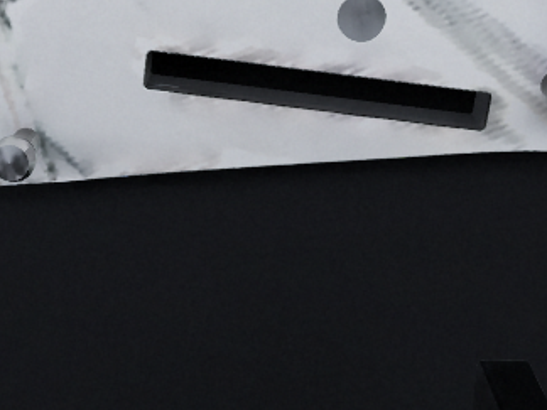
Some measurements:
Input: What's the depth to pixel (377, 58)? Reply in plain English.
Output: Pixel (377, 58) sits 36cm from the camera.
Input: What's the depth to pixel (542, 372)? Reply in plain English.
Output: Pixel (542, 372) sits 41cm from the camera.
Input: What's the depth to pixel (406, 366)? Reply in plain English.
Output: Pixel (406, 366) sits 41cm from the camera.
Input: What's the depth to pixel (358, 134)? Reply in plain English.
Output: Pixel (358, 134) sits 36cm from the camera.
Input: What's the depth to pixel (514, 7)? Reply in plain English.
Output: Pixel (514, 7) sits 35cm from the camera.
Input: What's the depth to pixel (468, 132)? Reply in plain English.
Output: Pixel (468, 132) sits 36cm from the camera.
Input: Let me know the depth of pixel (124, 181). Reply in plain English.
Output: The estimated depth of pixel (124, 181) from the camera is 39cm.
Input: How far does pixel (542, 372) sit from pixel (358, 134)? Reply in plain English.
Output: Between pixel (358, 134) and pixel (542, 372), the distance is 10cm.
